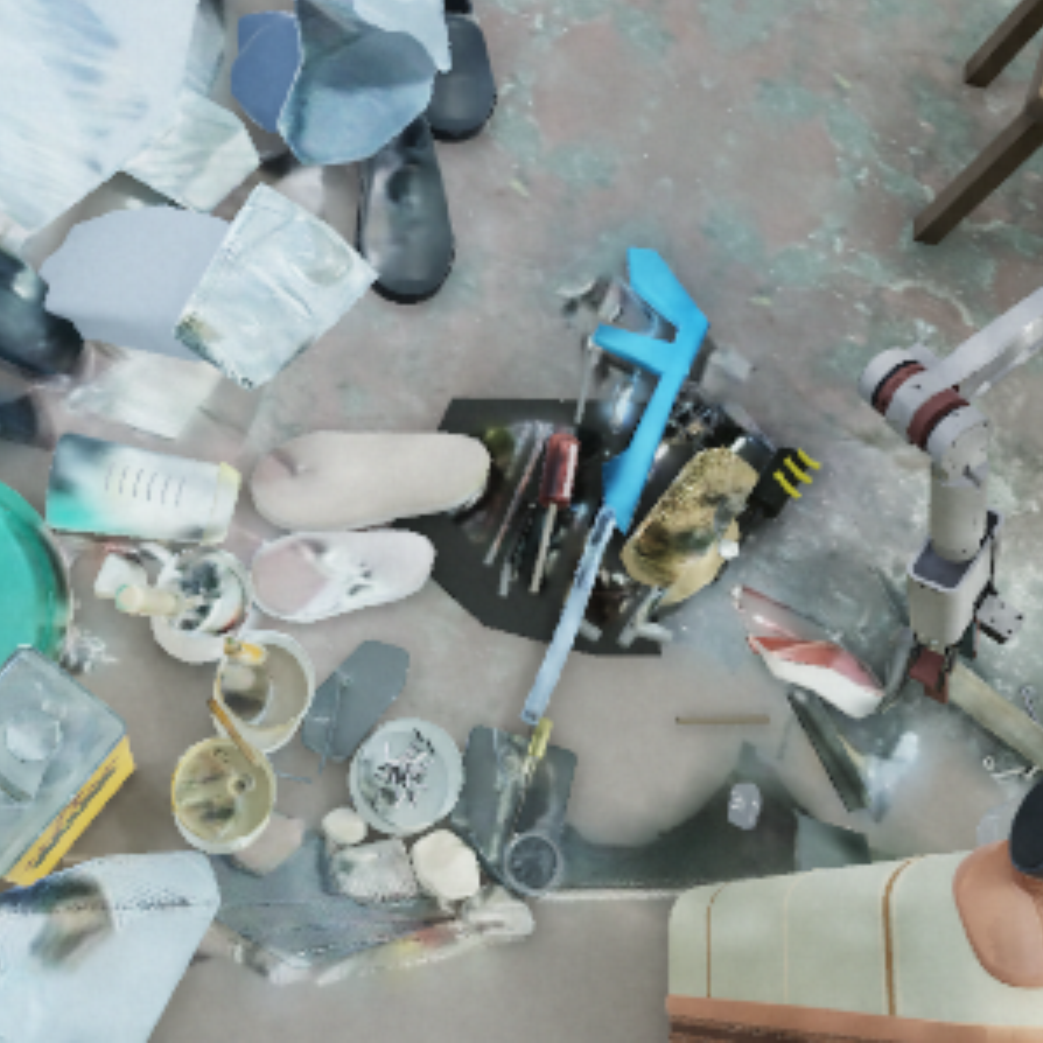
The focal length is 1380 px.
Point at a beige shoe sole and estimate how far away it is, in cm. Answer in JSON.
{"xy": [393, 477], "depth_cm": 115.7}
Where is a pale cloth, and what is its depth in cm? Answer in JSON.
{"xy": [197, 176], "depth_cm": 121.8}
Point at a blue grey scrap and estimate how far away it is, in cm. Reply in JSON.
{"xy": [323, 110], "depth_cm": 121.1}
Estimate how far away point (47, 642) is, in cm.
108.9
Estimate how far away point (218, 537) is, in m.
1.12
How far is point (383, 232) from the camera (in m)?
1.24
